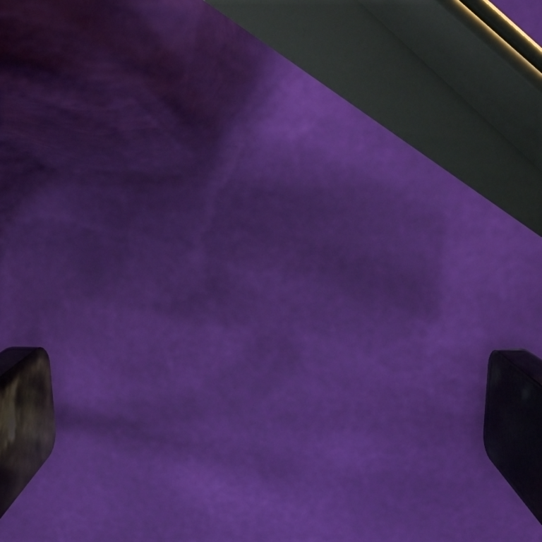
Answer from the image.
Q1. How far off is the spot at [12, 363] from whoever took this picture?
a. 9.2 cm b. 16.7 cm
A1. a

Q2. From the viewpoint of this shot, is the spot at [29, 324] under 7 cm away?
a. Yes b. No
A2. b

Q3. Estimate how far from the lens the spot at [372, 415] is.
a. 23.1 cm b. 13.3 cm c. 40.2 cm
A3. b

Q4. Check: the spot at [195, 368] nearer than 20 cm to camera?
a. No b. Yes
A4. b

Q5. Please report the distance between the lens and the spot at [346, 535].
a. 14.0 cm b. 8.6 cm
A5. a

